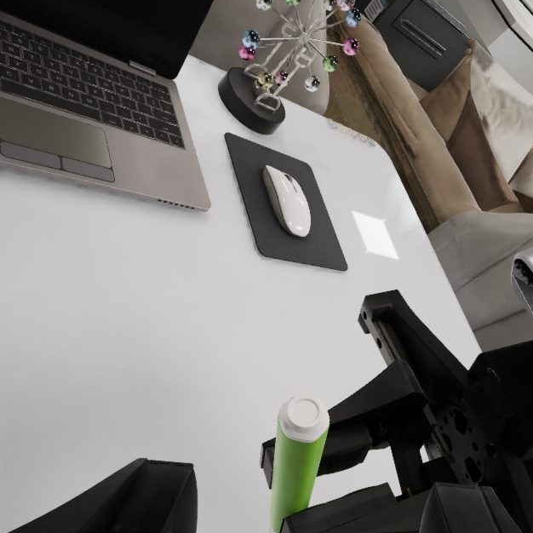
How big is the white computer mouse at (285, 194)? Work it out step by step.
Physical span ≈ 10.0 cm
Endpoints: (275, 168), (302, 236)
Apparent span = sqrt((302 - 275)^2 + (236 - 168)^2) = 73 px
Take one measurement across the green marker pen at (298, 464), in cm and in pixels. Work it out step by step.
Physical span ≈ 1.4 cm
Endpoints: (274, 462), (319, 466)
Apparent span = sqrt((319 - 274)^2 + (466 - 462)^2) = 45 px
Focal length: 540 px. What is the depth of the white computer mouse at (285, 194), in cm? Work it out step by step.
Depth = focal length * physical span / apparent span = 540 * 10.0 / 73 = 74.0 cm
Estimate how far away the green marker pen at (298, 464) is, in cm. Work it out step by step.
Depth = focal length * physical span / apparent span = 540 * 1.4 / 45 = 16.8 cm
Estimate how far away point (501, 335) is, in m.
1.20
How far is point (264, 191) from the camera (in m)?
0.70
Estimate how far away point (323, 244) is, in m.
0.73
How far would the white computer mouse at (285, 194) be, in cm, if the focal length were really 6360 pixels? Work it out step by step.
Depth = focal length * physical span / apparent span = 6360 * 10.0 / 73 = 871.2 cm
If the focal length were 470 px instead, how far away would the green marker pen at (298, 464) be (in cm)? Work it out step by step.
Depth = focal length * physical span / apparent span = 470 * 1.4 / 45 = 14.6 cm
